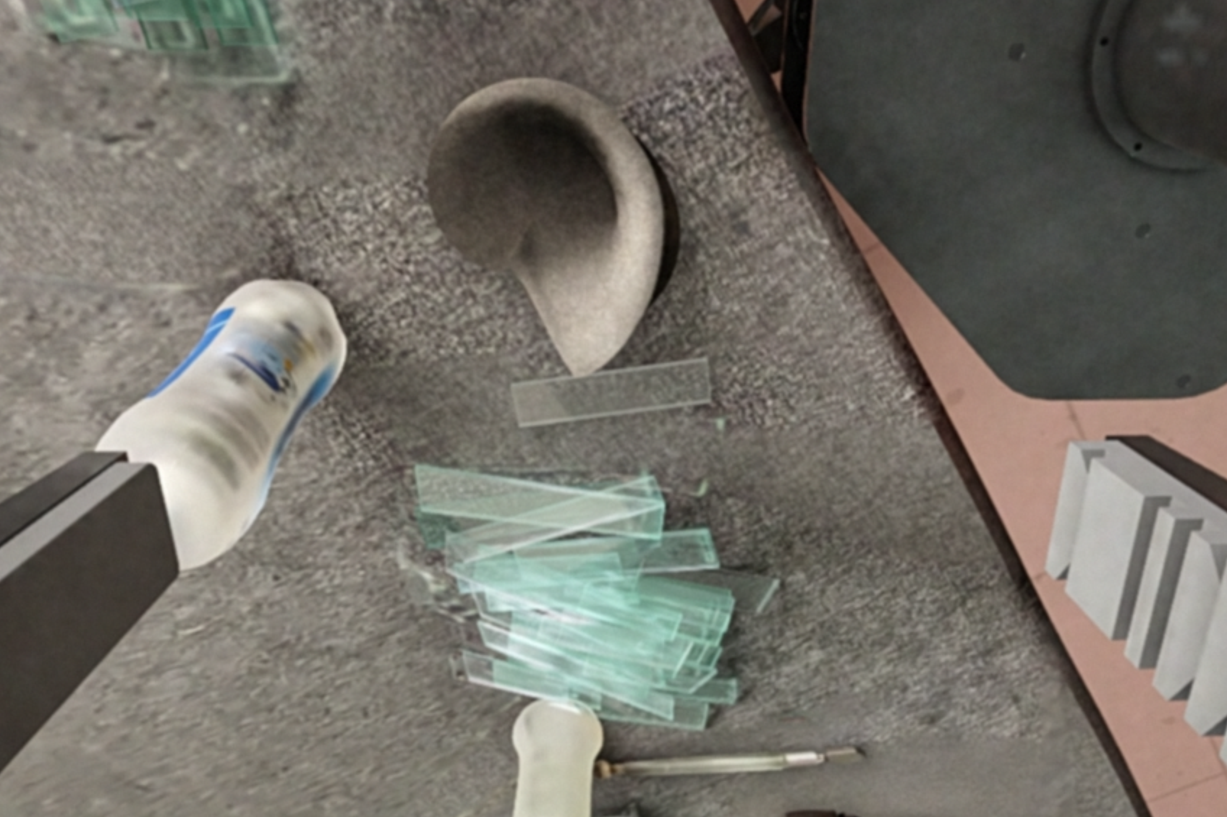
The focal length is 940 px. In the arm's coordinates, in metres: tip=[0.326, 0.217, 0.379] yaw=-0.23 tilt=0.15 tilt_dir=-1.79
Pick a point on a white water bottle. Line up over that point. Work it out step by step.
White water bottle: at (272, 337)
Where the gripper would land: (605, 34)
Offset right in the picture ≈ -0.149 m
Offset up in the picture ≈ -0.111 m
Picture right, in the arm's axes = (cos(yaw), sin(yaw)) = (cos(-0.23), sin(-0.23)) = (0.974, -0.228)
Picture up, in the arm's axes = (-sin(yaw), cos(yaw)) = (0.228, 0.974)
Move = offset right · picture right + offset up · picture up = -0.149 · (0.974, -0.228) + (-0.111) · (0.228, 0.974) = (-0.170, -0.074) m
Target = tip + move = (0.326, 0.217) + (-0.170, -0.074) = (0.156, 0.143) m
Distance to move = √((-0.170)² + (-0.074)²) = 0.185 m
Lined up to begin with (within 0.02 m)? 0.185 ≥ 0.02, so no
